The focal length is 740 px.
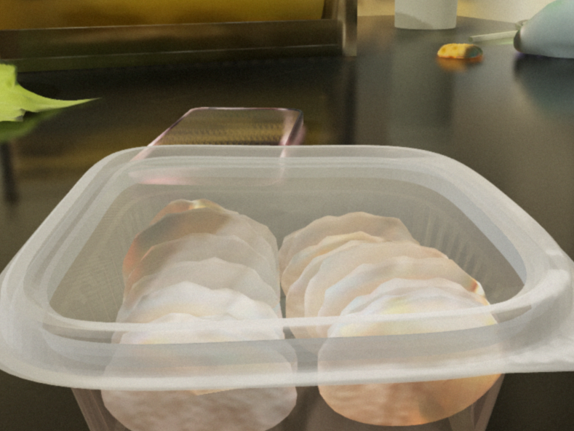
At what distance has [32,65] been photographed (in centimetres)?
75.0

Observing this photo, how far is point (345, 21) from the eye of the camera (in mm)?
839

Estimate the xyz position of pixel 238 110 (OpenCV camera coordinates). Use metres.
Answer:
(-0.033, -0.073, 0.514)

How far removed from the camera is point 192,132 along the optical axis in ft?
1.47

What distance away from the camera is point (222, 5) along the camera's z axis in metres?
0.84

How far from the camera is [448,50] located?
0.84 metres

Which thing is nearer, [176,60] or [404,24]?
[176,60]

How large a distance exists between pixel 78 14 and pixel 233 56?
17.0cm

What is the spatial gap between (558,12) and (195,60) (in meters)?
0.40

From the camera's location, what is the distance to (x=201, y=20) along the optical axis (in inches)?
33.41

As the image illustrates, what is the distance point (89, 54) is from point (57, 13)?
6.0 cm

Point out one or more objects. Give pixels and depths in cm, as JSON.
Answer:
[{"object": "clear container", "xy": [409, 289], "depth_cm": 14.2}, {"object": "wooden dispenser", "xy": [156, 41], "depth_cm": 79.8}]

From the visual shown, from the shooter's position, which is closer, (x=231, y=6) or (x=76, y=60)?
(x=76, y=60)

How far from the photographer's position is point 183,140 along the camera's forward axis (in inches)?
16.99

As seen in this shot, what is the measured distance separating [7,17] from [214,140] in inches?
17.90

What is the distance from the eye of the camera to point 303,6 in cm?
87.8

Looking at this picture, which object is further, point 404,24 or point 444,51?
point 404,24

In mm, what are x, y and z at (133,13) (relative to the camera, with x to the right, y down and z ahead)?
(-169, -223, 816)
